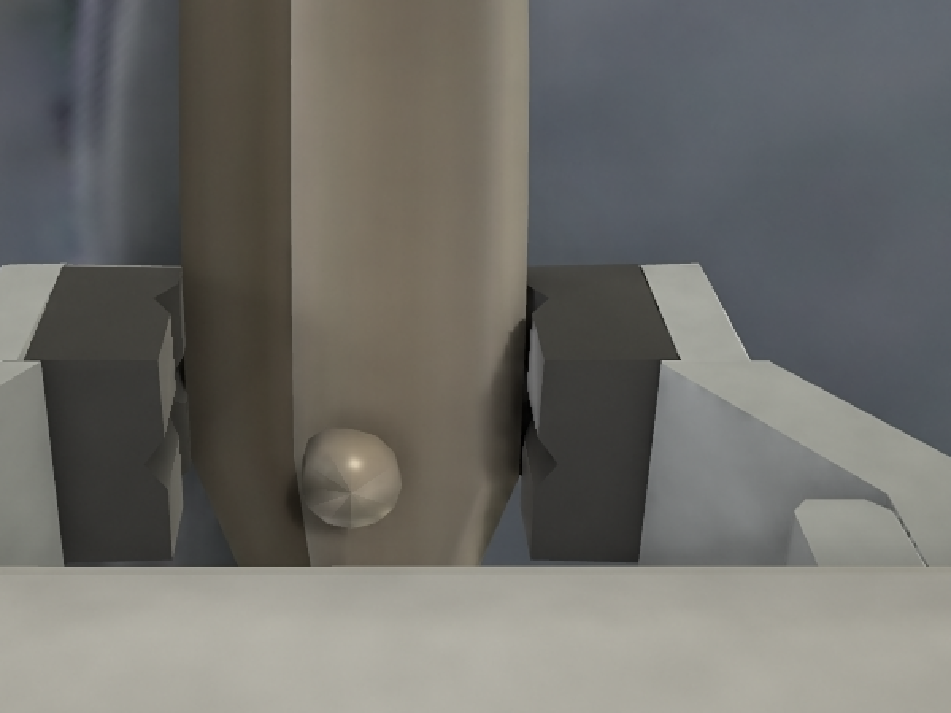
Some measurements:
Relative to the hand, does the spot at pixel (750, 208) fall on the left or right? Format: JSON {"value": "right"}
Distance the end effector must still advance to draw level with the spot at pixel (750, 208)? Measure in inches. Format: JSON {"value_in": 1.3}
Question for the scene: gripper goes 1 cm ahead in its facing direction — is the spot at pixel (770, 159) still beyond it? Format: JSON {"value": true}
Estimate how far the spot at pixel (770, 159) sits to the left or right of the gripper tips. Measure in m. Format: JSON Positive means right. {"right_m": 0.045}
